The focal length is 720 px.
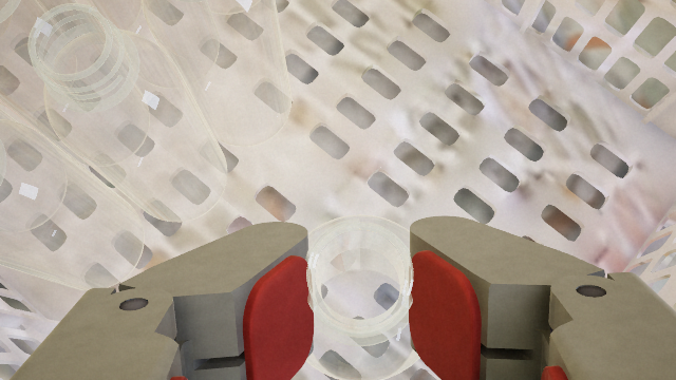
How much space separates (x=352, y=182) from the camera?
0.397 meters

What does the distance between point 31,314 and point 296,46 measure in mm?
202

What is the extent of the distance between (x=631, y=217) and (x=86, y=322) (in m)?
0.325

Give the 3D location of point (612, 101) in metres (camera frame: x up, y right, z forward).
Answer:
(0.050, 0.154, 0.408)

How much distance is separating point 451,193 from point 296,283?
0.229 m

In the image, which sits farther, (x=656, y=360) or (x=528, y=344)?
(x=528, y=344)

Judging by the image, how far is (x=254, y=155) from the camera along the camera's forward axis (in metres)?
0.401

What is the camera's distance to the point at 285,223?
0.198 metres

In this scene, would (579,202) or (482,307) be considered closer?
(482,307)

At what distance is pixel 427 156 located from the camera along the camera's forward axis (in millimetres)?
406

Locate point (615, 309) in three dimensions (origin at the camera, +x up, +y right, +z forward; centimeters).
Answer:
(-2.3, 5.4, 14.0)

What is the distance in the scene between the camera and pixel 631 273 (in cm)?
15.6

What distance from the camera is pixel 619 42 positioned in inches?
14.46

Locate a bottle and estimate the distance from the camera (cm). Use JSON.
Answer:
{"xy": [112, 87], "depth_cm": 24.4}

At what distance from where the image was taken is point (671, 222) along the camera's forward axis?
1.285ft

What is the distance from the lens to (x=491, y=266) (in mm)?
165

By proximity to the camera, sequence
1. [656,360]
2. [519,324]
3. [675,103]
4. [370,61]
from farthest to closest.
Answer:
[370,61] → [675,103] → [519,324] → [656,360]

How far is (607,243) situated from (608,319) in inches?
10.57
